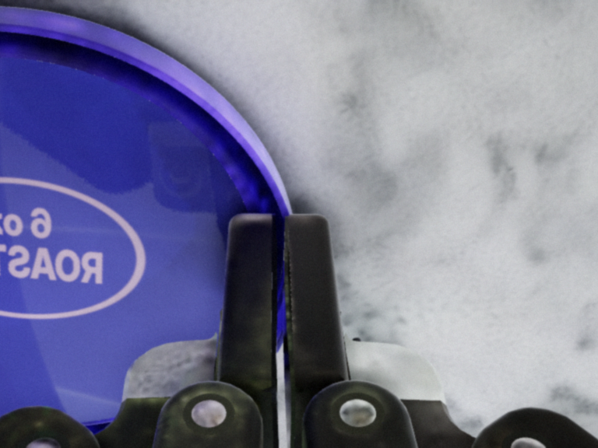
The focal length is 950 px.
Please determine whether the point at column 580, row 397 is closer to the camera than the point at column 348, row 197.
no

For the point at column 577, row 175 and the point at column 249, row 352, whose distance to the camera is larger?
point at column 577, row 175

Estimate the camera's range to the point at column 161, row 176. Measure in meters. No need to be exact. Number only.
0.14

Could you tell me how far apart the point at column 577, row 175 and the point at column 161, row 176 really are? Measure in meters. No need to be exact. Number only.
0.06

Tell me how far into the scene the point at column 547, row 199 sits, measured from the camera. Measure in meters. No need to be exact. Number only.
0.15

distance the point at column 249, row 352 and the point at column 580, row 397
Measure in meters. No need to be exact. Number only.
0.09

